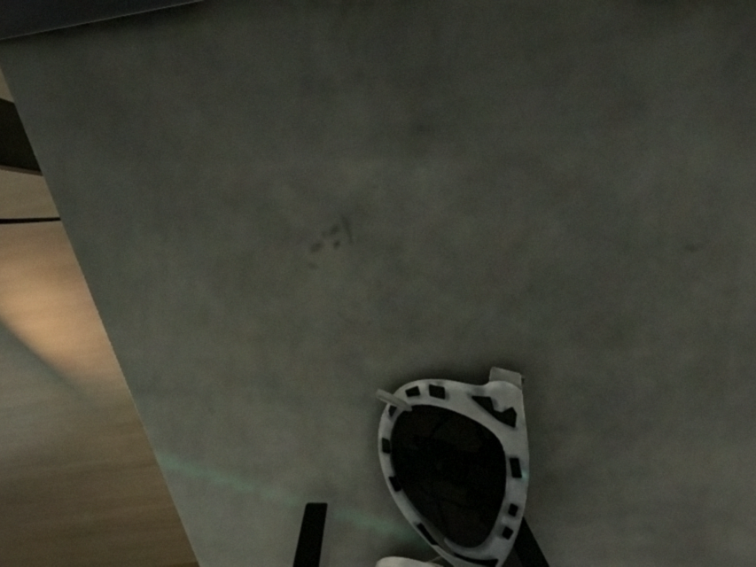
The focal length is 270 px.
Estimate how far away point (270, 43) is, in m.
0.07
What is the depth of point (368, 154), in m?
0.08
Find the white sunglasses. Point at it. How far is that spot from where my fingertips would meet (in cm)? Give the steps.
Where the fingertips would meet: pixel (408, 511), depth ≈ 9.7 cm
White sunglasses: pixel (449, 488), depth ≈ 8.1 cm
Forward = object depth − fingertip depth = 8.1 − 9.7 = -1.6 cm
Right of the fingertips ≈ 1.0 cm
Down from the fingertips ≈ -2.0 cm
Total distance = √(forward² + right² + down²) = √((-1.6)² + 1.0² + (-2.0)²) = 2.7 cm
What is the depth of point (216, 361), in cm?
9.5
